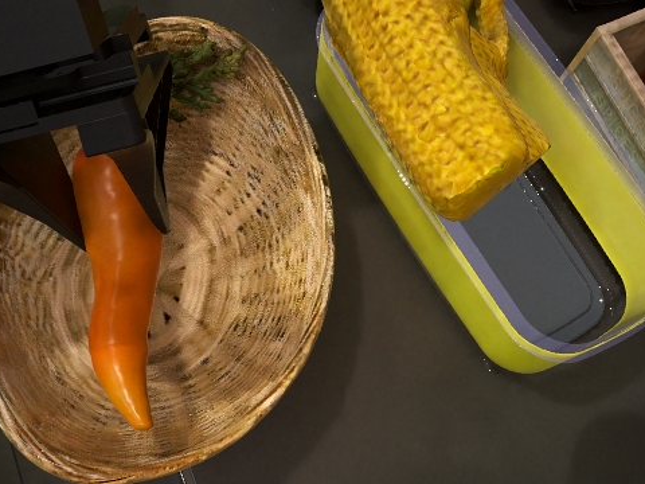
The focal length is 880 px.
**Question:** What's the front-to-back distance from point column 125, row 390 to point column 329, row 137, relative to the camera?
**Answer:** 0.181 m

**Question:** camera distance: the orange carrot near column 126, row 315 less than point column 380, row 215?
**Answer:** Yes

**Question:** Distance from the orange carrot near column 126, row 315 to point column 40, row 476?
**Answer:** 0.966 m

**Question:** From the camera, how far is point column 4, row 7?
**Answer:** 0.224 m

